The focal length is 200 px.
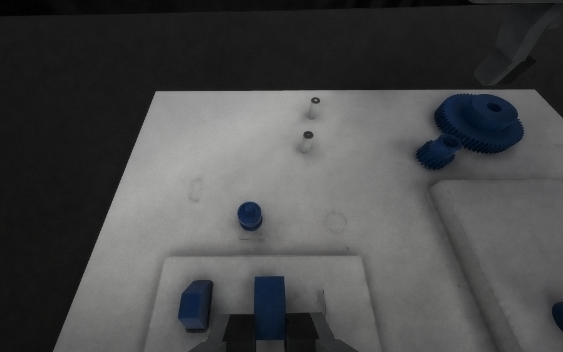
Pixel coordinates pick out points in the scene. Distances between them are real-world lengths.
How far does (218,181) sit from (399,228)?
132mm

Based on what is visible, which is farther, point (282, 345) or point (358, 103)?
point (358, 103)

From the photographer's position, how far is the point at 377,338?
9.8cm

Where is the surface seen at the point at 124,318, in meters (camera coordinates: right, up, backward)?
(-0.087, -0.079, -0.099)

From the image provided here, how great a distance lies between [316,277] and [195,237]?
0.080 metres

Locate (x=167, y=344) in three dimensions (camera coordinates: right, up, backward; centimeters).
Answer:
(-5.6, -8.3, -8.9)

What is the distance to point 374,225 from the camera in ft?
0.451

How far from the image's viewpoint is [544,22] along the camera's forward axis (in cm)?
11.3

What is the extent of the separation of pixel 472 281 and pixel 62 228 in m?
0.266

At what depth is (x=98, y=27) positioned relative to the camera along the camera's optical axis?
10.43 inches

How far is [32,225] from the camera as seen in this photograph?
12.6 cm

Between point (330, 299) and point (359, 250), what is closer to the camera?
point (330, 299)

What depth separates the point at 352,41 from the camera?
0.891ft

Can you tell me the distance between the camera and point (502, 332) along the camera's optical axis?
0.104 metres

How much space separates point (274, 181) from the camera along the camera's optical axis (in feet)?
0.492

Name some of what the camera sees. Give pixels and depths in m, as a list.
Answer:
- small blue stepped cylinder [253,217]: 0.108 m
- small blue gear [428,152]: 0.160 m
- small blue block [198,314]: 0.084 m
- big blue round gear [489,129]: 0.173 m

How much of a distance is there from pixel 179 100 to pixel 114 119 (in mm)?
64

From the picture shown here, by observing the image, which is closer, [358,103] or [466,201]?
[466,201]
